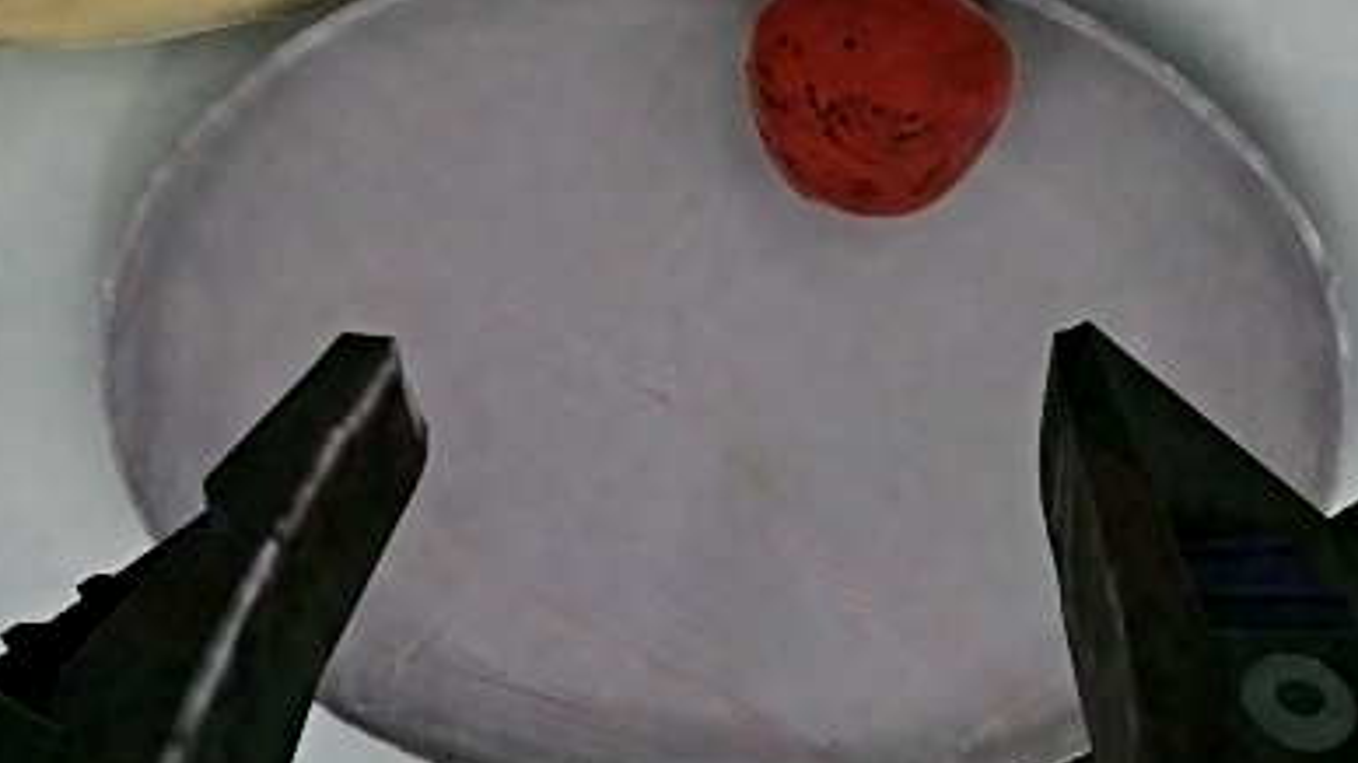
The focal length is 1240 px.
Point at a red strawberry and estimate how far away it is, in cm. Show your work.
Position in the image: (887, 131)
Opposite edges: (745, 61), (1004, 125)
Size in pixels = sqrt((1004 - 745)^2 + (125 - 61)^2) = 267 px
True size: about 4.4 cm
Distance = focal length * true size / size in pixels = 1240 * 4.4 / 267 = 20.4 cm
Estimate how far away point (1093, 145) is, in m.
0.24
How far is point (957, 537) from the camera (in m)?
0.30
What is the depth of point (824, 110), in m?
0.20
